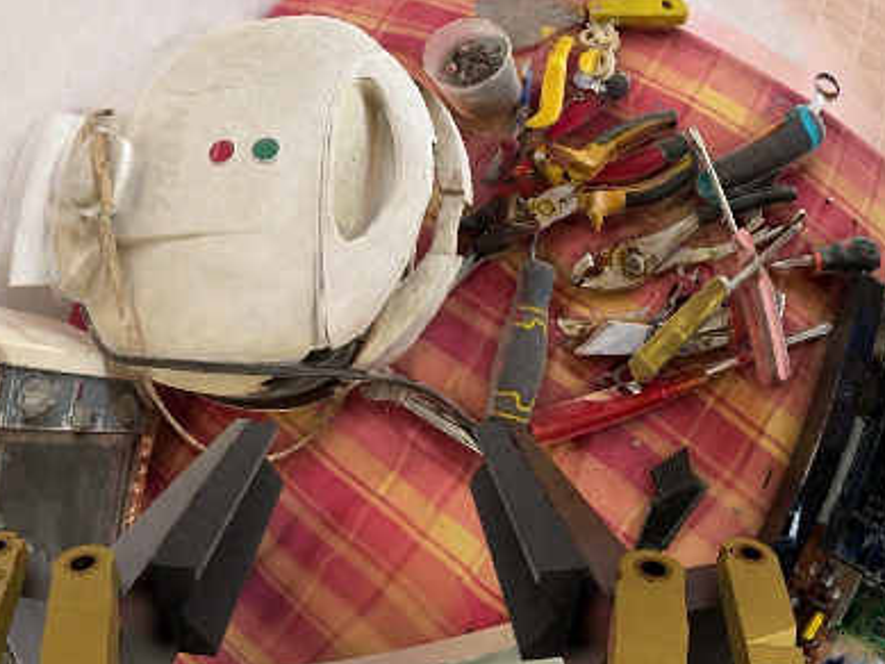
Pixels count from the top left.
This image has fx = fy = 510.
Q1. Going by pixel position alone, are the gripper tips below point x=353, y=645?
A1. no

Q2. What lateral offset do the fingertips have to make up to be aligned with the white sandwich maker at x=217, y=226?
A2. 10.3 cm to the left

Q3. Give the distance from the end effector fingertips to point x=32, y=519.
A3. 33.6 cm

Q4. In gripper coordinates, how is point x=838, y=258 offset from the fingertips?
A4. 33.0 cm to the right; 7.8 cm up; 14.3 cm forward

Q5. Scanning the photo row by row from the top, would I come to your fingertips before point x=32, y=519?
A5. yes

